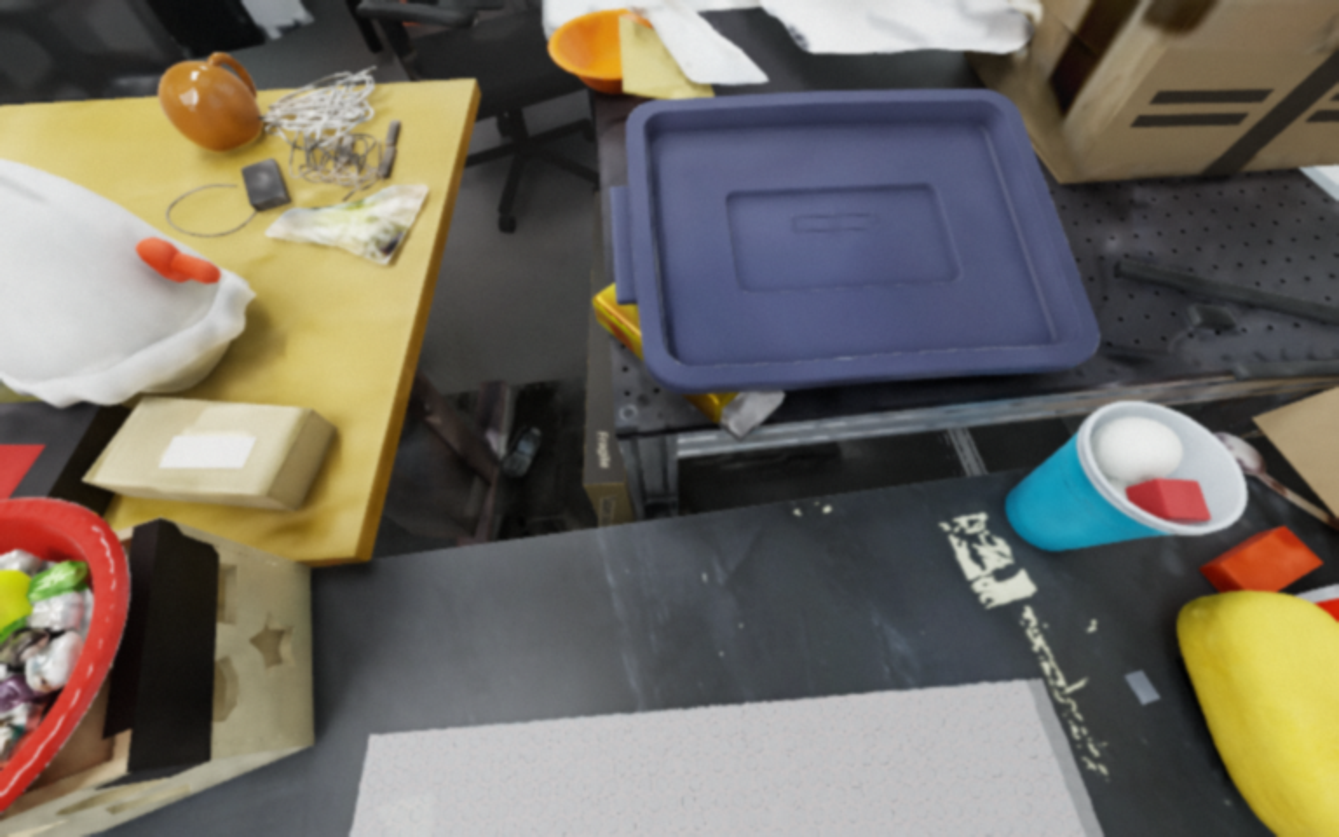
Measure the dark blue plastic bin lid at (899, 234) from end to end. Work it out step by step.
Real size ≈ 36.6 cm
Endpoints: (614, 250), (1061, 226)
Size in pixels = √((1061 − 614)² + (250 − 226)²) = 448 px
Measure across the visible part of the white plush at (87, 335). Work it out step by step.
Real size ≈ 17.5 cm
Endpoints: (61, 407), (132, 214)
Size in pixels = √((132 − 61)² + (407 − 214)²) = 206 px
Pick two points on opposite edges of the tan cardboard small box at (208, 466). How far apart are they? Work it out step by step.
Real size ≈ 9.1 cm
Endpoints: (206, 503), (214, 401)
Size in pixels = √((214 − 206)² + (503 − 401)²) = 102 px
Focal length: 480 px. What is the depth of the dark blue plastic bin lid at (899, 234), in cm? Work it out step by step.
Distance from the camera = focal length × real size / size in pixels = 480 × 36.6 / 448 = 39.2 cm
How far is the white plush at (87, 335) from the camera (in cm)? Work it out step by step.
Distance from the camera = focal length × real size / size in pixels = 480 × 17.5 / 206 = 40.8 cm
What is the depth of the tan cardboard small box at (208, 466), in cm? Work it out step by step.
Distance from the camera = focal length × real size / size in pixels = 480 × 9.1 / 102 = 42.8 cm
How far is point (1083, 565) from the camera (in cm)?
40.7
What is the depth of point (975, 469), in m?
1.087
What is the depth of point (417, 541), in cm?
116.5
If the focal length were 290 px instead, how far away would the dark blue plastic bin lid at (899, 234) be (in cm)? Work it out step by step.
Distance from the camera = focal length × real size / size in pixels = 290 × 36.6 / 448 = 23.7 cm
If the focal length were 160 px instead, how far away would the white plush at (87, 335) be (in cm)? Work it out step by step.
Distance from the camera = focal length × real size / size in pixels = 160 × 17.5 / 206 = 13.6 cm
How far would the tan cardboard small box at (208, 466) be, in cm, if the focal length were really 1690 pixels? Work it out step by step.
Distance from the camera = focal length × real size / size in pixels = 1690 × 9.1 / 102 = 150.8 cm
